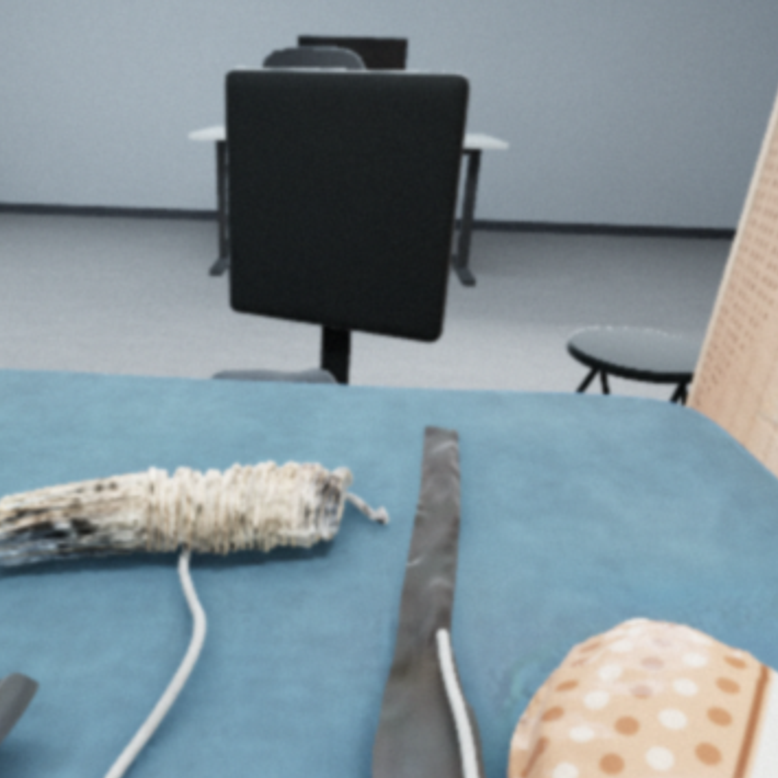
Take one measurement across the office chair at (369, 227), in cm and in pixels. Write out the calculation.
Physical span ≈ 41.9 cm
Opposite edges: (228, 220), (453, 232)
Apparent span = √((453 − 228)² + (232 − 220)²) = 225 px
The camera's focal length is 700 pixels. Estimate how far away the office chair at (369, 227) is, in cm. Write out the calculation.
Distance from the camera = focal length × physical span ÷ apparent span = 700 × 41.9 ÷ 225 = 130.4 cm
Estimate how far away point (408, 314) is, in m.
1.234
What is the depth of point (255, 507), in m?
0.342
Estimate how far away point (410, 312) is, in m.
1.231
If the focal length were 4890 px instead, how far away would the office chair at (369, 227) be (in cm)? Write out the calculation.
Distance from the camera = focal length × physical span ÷ apparent span = 4890 × 41.9 ÷ 225 = 910.6 cm
